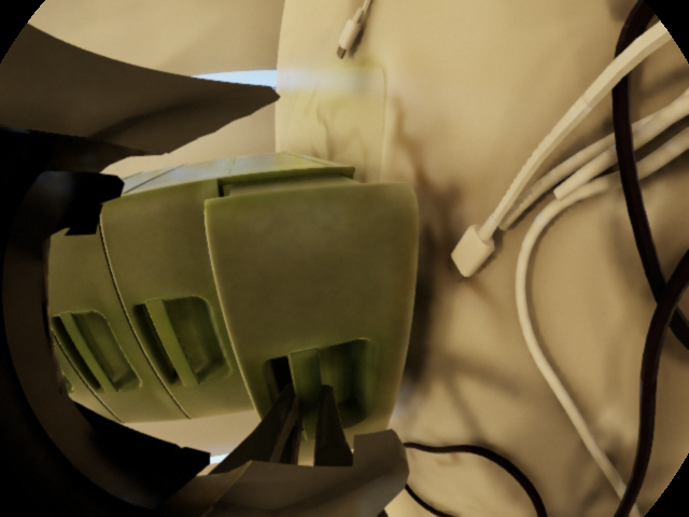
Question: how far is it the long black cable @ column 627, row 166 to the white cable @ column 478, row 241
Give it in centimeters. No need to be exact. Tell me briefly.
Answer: Just about 5 cm.

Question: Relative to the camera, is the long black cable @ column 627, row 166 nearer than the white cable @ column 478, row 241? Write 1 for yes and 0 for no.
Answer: 1

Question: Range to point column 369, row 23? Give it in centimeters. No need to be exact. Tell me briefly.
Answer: About 11 cm from the camera.

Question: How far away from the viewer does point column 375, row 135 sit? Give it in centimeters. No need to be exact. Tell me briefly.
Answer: Close to 13 cm.

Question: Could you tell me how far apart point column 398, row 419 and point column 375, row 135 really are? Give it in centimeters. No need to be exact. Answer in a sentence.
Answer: The distance is about 18 cm.

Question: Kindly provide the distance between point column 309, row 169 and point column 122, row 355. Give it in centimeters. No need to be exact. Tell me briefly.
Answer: Somewhere around 16 cm.

